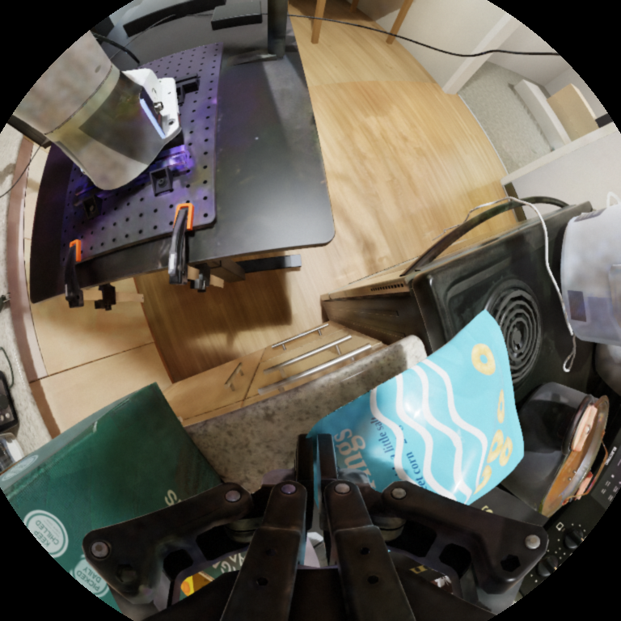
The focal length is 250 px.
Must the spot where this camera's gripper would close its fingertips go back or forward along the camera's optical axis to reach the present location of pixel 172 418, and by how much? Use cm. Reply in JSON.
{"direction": "forward", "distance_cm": 16.7}

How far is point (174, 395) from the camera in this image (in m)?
0.719

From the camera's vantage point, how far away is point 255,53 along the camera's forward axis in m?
0.278

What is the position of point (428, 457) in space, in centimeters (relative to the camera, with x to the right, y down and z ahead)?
(6.5, 8.0, 10.7)

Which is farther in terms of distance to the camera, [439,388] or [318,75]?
[318,75]

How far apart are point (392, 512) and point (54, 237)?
0.574 m

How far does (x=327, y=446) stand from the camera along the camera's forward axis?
9.7 centimetres

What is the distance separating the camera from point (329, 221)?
312mm

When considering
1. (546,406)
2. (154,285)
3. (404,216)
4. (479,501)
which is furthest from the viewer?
(404,216)

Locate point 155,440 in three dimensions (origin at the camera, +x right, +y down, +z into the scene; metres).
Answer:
(-0.182, 0.152, 0.221)

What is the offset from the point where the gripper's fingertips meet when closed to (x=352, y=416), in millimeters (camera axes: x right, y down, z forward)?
(21, -14, 9)

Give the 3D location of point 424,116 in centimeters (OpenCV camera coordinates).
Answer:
(80.0, -136.9, 122.0)

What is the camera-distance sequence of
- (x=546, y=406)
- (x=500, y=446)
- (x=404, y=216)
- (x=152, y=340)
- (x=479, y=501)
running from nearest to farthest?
(x=500, y=446)
(x=479, y=501)
(x=546, y=406)
(x=152, y=340)
(x=404, y=216)

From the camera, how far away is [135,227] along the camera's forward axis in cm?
27.1

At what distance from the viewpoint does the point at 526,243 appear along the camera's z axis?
0.286 metres

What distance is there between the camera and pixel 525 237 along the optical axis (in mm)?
285

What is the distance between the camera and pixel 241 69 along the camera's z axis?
285 millimetres

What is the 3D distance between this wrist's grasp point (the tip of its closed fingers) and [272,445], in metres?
0.233

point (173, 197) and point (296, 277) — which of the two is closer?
point (173, 197)

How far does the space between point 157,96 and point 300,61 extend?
0.897 feet

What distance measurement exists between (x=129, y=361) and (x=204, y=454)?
2.315ft

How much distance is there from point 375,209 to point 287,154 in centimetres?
102.3

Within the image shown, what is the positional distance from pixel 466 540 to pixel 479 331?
0.148m

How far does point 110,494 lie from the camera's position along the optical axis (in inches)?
4.53

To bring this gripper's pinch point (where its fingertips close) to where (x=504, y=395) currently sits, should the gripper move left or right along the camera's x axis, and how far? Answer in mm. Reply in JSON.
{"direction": "right", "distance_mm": 144}

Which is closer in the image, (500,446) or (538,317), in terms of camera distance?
(500,446)

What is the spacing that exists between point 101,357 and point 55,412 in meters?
0.288
